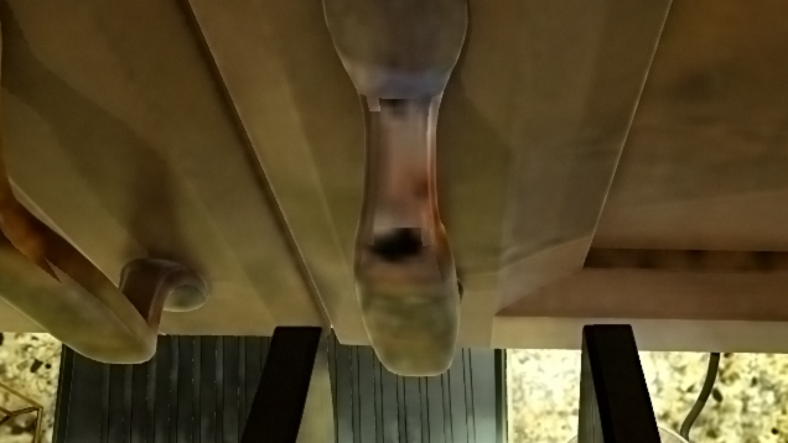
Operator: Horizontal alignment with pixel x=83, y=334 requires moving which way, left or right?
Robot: Hmm, left.
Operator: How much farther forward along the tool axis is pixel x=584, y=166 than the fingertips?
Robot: Pixel x=584, y=166: 0.021 meters.
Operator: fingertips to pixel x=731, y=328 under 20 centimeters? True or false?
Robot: True.
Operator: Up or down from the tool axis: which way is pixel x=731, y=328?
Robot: It's down.
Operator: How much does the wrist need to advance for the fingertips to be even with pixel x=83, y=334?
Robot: Something like 0.011 meters.
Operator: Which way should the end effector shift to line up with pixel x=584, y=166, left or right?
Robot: It's right for pixel x=584, y=166.
